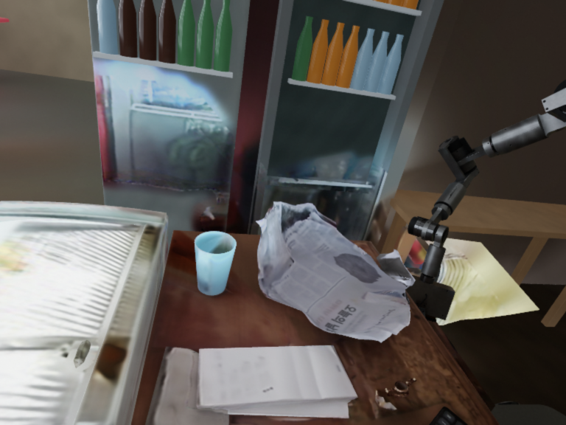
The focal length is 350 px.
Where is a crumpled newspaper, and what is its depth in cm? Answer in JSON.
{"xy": [301, 278], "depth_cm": 79.2}
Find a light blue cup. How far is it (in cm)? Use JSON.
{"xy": [219, 263], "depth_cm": 65.0}
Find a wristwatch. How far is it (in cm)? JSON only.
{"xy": [404, 387], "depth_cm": 57.2}
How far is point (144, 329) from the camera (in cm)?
53.5
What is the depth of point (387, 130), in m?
1.453
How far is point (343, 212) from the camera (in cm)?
167.5
